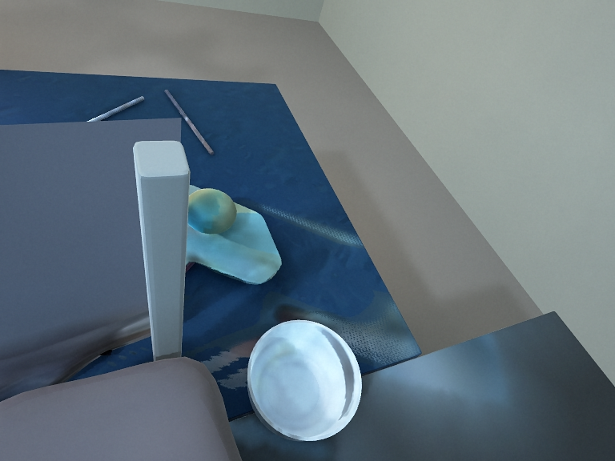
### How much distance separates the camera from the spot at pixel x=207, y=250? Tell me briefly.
Approximately 49.8 cm.

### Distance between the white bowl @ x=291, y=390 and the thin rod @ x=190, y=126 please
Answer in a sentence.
They're about 49.7 cm apart.

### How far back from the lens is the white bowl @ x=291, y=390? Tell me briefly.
Roughly 44.1 cm.

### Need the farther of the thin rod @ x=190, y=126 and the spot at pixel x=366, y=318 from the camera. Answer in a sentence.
The thin rod @ x=190, y=126 is deeper.

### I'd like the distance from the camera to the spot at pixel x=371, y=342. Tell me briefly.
About 51.4 cm from the camera.

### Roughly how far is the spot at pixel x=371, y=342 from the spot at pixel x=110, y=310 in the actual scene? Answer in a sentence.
I get 33.4 cm.

